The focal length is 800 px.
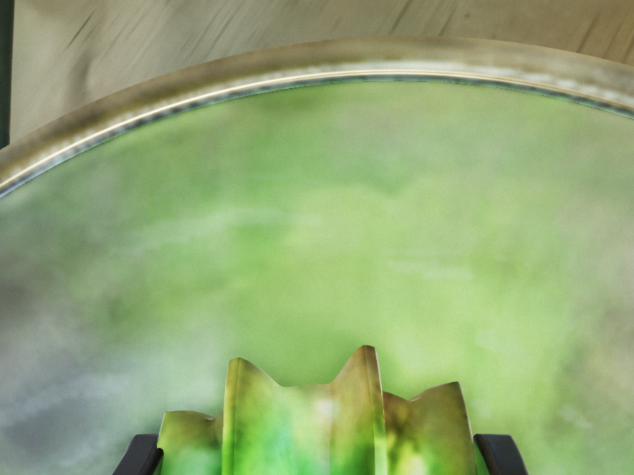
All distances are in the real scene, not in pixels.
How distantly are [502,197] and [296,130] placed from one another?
3.6cm

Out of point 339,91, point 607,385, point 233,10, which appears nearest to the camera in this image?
point 339,91

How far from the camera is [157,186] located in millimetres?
134

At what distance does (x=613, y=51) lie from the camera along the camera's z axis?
19.8 cm

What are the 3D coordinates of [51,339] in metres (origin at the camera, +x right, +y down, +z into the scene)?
(-0.048, 0.019, 0.147)

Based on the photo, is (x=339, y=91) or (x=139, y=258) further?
(x=139, y=258)

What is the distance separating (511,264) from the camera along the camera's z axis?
0.14 meters

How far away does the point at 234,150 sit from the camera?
0.13 m

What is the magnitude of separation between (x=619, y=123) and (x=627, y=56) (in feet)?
0.33

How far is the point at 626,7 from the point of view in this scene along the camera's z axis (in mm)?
203

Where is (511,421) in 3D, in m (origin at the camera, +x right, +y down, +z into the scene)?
(0.039, 0.037, 0.157)

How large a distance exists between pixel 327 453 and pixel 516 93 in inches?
2.48

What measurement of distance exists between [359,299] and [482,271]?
2.5 centimetres

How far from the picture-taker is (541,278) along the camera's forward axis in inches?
5.54

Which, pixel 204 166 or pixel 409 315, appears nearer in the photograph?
pixel 204 166

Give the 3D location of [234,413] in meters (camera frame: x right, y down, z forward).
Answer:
(-0.012, 0.027, 0.121)

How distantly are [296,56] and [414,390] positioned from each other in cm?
7.6

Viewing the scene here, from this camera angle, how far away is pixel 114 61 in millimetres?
232

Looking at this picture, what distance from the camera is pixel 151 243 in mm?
143

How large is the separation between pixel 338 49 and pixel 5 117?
105 millimetres

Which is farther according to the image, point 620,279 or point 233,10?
point 233,10

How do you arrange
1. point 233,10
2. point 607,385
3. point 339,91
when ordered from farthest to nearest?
1. point 233,10
2. point 607,385
3. point 339,91

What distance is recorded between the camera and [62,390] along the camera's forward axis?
153 millimetres
